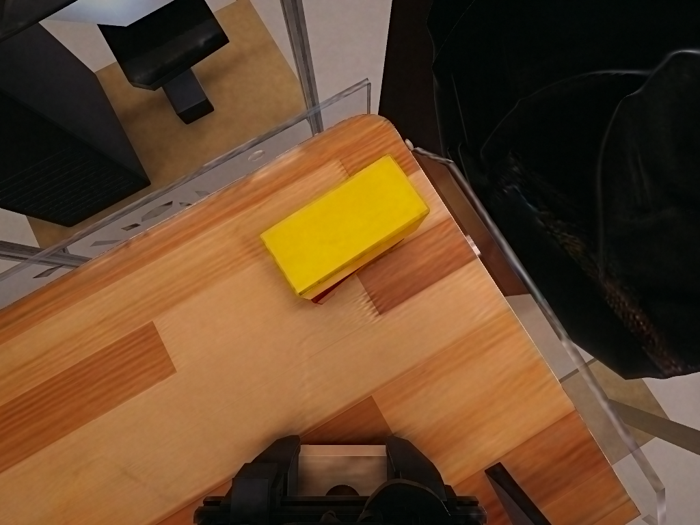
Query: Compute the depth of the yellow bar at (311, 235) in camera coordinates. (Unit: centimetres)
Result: 12.2 centimetres
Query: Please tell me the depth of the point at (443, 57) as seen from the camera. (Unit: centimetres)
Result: 29.1 centimetres
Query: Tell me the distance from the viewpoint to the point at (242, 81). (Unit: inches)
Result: 23.7 inches
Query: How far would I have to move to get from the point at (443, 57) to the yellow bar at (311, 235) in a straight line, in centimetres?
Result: 26.2 centimetres
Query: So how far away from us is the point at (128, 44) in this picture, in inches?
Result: 7.7 inches
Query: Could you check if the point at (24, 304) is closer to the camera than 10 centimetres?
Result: No
